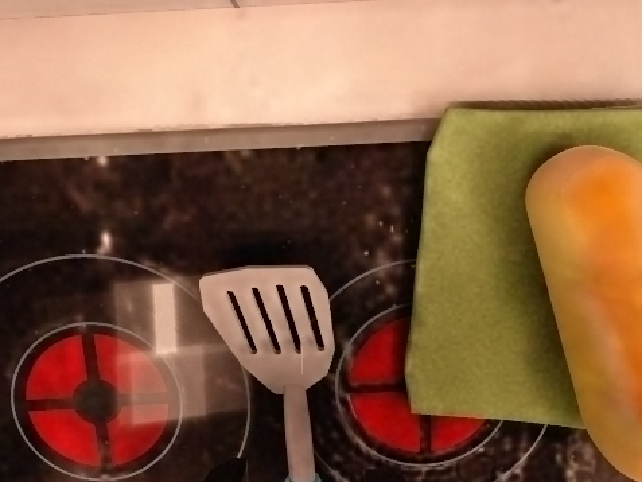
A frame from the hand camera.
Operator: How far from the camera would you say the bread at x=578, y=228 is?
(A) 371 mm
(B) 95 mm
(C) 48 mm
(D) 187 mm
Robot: B
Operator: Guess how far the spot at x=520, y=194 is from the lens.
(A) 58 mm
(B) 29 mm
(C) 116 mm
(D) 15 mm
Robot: C
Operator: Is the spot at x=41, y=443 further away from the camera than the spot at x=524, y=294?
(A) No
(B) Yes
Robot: B
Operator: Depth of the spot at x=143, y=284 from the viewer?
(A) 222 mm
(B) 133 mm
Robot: B
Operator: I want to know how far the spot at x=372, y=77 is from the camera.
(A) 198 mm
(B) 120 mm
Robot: B
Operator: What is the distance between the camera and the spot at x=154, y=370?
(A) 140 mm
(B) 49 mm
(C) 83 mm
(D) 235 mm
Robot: A
